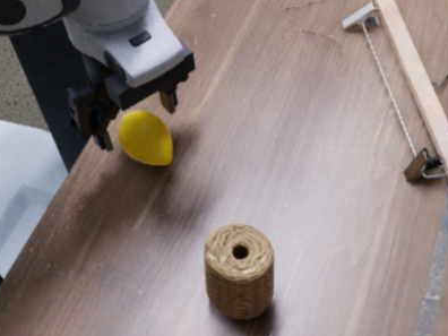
Jaw opening for the yellow lemon?
Around 6.4cm.

Report the depth value at the yellow lemon.
Around 84.5cm.

Estimate how far from the lens the wooden hanger is.
Around 90.2cm.

